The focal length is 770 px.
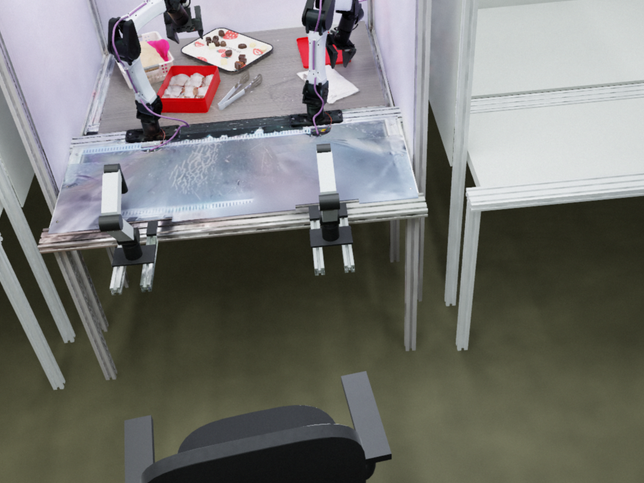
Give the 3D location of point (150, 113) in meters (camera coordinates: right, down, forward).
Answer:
(-0.618, -0.463, 2.771)

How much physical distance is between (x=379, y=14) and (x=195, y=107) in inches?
35.21

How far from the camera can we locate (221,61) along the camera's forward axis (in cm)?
319.7

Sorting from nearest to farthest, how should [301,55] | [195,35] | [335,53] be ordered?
[335,53] < [301,55] < [195,35]

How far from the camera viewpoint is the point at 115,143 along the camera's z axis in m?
2.84

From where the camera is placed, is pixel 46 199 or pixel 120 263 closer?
pixel 120 263

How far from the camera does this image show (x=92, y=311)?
2.77 m

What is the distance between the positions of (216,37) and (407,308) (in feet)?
4.83

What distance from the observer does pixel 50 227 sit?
2.51 m

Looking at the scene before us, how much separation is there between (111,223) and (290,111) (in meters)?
1.03

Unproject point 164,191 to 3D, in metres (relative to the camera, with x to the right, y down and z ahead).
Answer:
(-0.534, -0.169, 2.606)

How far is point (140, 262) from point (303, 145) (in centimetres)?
75.2

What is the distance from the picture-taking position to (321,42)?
2.68 meters

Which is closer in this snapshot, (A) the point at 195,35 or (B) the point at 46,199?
(B) the point at 46,199

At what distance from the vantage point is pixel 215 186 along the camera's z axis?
2.61 metres

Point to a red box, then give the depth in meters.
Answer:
(178, 102), 2.934 meters

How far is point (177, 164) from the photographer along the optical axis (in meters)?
2.72

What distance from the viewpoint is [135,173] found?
8.832 feet
